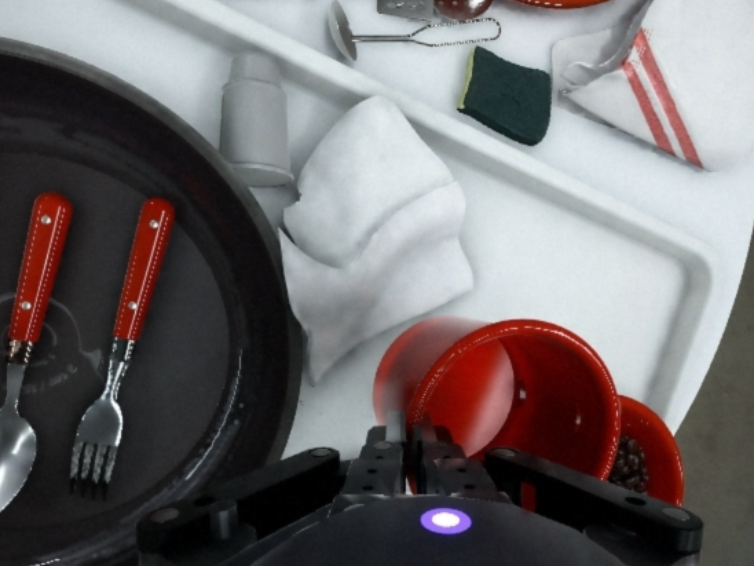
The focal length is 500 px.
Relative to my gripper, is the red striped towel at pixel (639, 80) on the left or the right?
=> right
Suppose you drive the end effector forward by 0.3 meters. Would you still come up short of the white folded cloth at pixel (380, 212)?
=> no
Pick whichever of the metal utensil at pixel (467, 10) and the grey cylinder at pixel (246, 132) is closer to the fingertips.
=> the grey cylinder
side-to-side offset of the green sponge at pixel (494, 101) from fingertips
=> 0.065 meters to the right
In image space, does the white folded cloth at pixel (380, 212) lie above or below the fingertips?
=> above
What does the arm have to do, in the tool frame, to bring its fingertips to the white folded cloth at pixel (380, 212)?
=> 0.015 meters to the left; 0.099 meters up; 0.119 meters forward
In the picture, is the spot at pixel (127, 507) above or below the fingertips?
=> below
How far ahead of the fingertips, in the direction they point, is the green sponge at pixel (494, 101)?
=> about 0.178 meters
